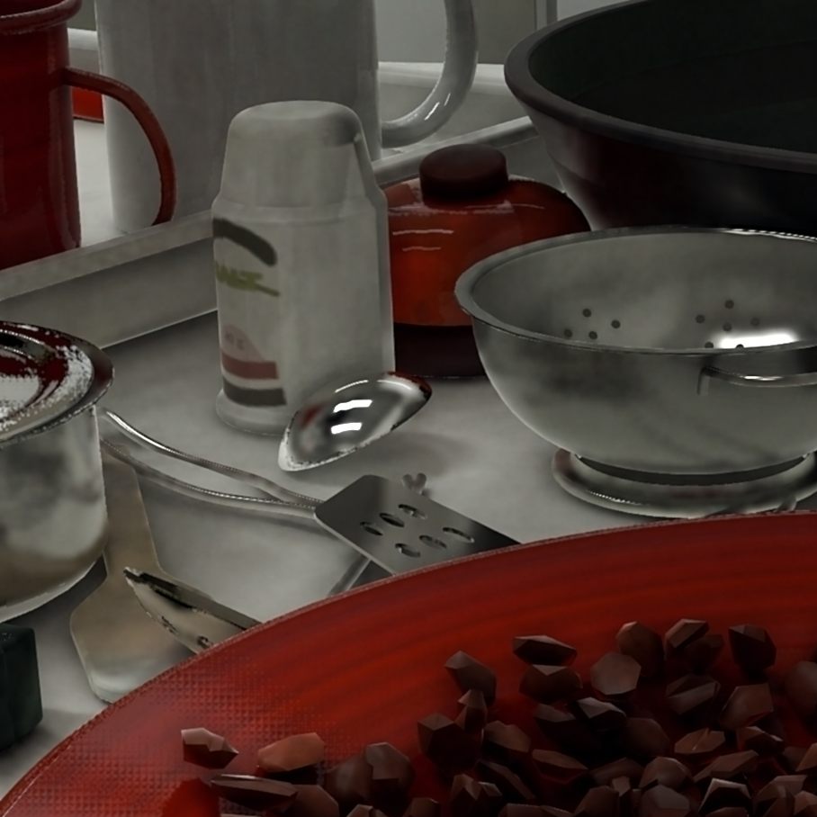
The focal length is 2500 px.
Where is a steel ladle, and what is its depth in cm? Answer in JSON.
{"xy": [333, 415], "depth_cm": 53.0}
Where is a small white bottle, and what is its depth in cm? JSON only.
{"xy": [297, 322], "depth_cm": 55.6}
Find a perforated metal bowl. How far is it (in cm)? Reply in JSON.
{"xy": [738, 380], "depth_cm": 46.3}
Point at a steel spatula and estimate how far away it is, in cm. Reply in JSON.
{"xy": [366, 517], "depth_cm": 48.4}
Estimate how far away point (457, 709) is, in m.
0.38
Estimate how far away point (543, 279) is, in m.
0.55
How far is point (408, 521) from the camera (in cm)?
48.2
